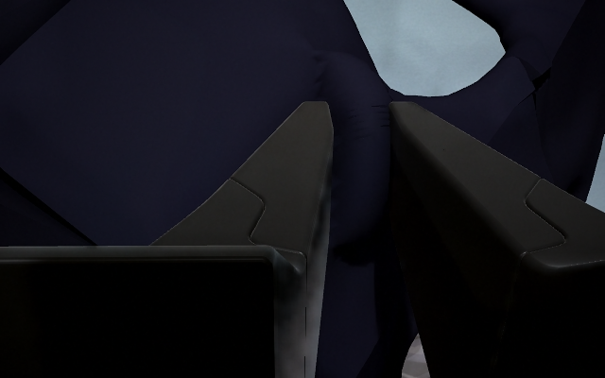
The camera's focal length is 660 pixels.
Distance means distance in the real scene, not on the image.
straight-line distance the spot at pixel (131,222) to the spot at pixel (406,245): 4.7cm.
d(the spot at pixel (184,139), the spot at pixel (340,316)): 4.2cm.
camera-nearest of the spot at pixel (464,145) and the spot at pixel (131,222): The spot at pixel (464,145).
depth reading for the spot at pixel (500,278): 6.4cm.
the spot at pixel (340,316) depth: 12.1cm.
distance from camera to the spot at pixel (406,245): 9.5cm.
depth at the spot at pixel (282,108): 11.5cm.
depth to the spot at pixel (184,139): 11.4cm.
